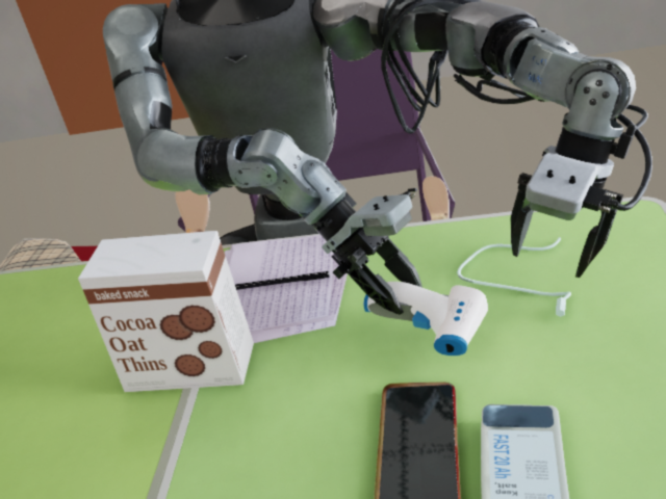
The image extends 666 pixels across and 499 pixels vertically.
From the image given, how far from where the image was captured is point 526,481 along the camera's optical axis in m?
0.637

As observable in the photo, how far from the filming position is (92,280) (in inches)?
30.30

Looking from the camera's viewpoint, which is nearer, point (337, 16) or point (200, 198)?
point (337, 16)

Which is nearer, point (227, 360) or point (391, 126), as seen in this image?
point (227, 360)

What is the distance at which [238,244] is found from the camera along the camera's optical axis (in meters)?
1.098

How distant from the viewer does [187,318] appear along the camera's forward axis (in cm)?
78.8

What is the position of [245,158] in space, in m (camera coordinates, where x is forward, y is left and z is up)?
(0.822, 0.098, 0.101)

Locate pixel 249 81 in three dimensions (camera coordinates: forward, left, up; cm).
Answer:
(93.1, 10.6, 21.2)

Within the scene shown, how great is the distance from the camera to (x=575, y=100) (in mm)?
671

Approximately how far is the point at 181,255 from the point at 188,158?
13.3 centimetres

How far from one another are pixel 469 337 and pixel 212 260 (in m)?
0.282

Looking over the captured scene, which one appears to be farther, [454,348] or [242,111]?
[242,111]

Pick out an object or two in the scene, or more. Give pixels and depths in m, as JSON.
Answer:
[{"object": "black phone", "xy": [417, 472], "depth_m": 0.686}, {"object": "white cord", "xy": [559, 309], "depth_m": 0.833}, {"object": "black pen", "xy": [326, 274], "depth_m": 0.981}, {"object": "white box", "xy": [181, 335], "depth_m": 0.805}]

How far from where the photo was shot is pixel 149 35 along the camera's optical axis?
92.7 cm

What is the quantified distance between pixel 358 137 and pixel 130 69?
749 mm

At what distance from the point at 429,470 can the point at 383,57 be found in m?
0.454

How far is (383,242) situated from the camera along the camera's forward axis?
33.25 inches

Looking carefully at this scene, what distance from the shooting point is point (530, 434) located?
67.9cm
